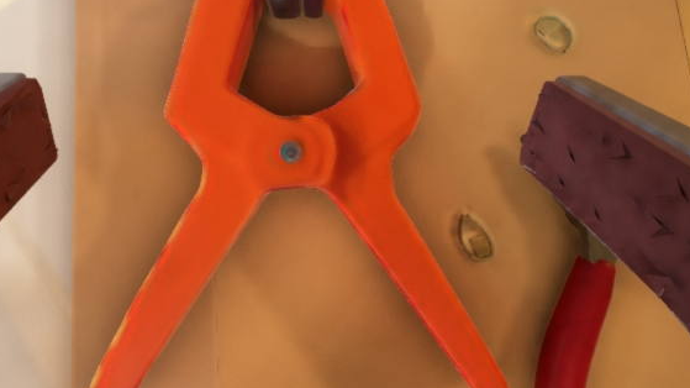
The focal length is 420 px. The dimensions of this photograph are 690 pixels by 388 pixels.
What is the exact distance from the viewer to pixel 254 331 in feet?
0.466

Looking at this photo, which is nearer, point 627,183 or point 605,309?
point 627,183

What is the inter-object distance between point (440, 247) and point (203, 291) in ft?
0.266

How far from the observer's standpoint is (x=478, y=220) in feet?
0.509

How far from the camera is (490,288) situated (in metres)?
0.156

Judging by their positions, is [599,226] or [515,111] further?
[515,111]

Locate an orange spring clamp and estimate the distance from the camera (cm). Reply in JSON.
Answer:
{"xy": [353, 130], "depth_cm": 12.5}

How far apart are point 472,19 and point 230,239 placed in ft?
0.379

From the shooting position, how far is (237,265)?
14.1 centimetres

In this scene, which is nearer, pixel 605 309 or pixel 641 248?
pixel 641 248

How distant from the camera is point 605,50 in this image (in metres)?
0.163

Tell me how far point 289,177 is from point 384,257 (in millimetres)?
35

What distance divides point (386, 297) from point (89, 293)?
100mm

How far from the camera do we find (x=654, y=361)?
0.542ft

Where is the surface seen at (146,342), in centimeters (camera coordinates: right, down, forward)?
(-5.8, 4.2, 11.6)

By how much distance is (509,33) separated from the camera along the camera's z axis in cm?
15.7

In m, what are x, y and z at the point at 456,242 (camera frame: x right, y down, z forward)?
(0.035, 0.015, 0.154)

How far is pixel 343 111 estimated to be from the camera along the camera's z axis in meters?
0.124

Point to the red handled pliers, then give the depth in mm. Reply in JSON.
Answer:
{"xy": [553, 387], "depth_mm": 149}
